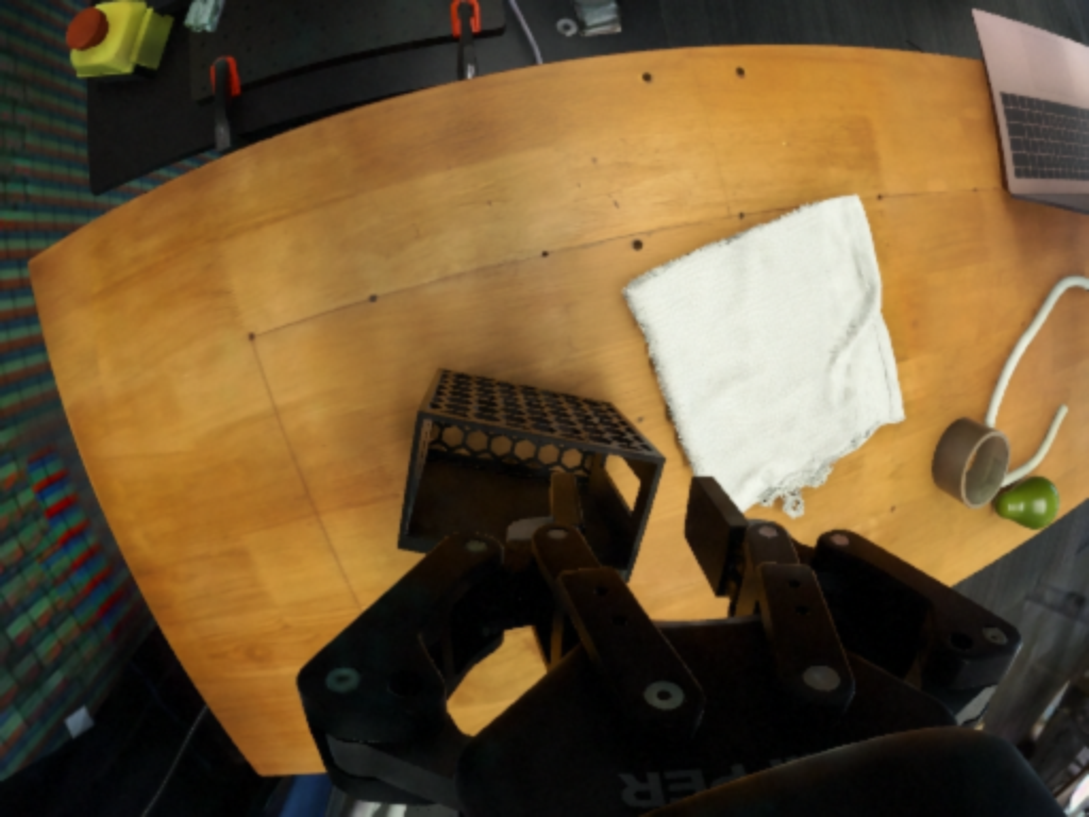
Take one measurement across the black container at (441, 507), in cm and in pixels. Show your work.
Physical size ~ 13.3 cm
Opposite edges: (410, 457), (652, 501)
Size in pixels = sqrt((652 - 410)**2 + (501 - 457)**2) = 246 px
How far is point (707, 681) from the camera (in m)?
0.080
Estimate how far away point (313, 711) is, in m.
0.071
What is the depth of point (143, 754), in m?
0.435
